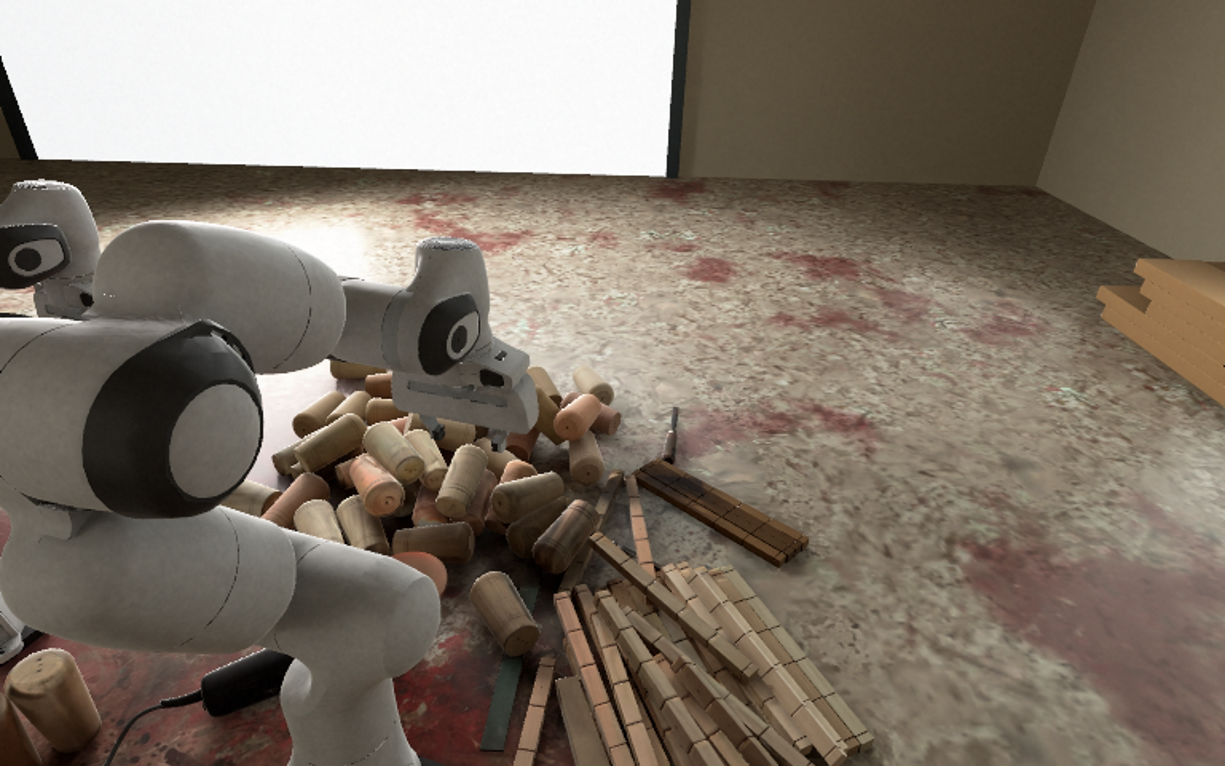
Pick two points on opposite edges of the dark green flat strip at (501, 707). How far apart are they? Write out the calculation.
Real span ≈ 14.3 cm
Opposite edges: (491, 751), (514, 656)
Apparent span = √((514 - 491)² + (751 - 656)²) = 98 px
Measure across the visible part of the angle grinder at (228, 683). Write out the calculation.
Real span ≈ 6.1 cm
Opposite edges: (221, 667), (239, 709)
Apparent span = √((239 - 221)² + (709 - 667)²) = 46 px
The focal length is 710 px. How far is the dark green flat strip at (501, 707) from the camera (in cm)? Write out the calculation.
Depth = focal length · real span / apparent span = 710 · 14.3 / 98 = 103.6 cm
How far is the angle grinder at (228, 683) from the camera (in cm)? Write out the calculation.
Depth = focal length · real span / apparent span = 710 · 6.1 / 46 = 94.2 cm
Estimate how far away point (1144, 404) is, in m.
1.739
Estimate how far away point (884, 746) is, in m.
0.953
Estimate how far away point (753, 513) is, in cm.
132.2
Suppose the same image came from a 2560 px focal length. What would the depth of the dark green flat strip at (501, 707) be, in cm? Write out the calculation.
Depth = focal length · real span / apparent span = 2560 · 14.3 / 98 = 373.6 cm
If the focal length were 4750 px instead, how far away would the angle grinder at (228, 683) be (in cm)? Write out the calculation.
Depth = focal length · real span / apparent span = 4750 · 6.1 / 46 = 629.9 cm
